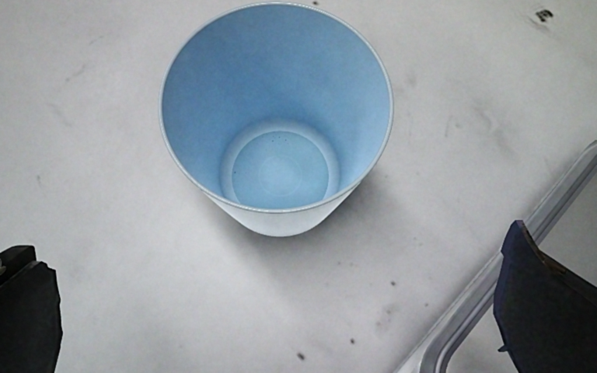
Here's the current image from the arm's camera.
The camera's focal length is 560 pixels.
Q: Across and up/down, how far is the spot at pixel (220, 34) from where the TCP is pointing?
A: Left: 0.020 m, up: 0.040 m
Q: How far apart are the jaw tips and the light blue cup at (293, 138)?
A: About 0.135 m
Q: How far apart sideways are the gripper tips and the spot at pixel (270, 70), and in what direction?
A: Left: 0.004 m
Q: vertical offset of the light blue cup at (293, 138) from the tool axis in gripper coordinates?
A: Down: 0.015 m
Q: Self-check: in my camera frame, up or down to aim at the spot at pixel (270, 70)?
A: Up
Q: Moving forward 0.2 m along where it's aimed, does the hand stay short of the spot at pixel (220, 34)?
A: No
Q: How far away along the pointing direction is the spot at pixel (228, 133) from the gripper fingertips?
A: About 0.124 m
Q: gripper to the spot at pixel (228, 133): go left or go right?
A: Left
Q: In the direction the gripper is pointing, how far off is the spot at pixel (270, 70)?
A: About 0.113 m
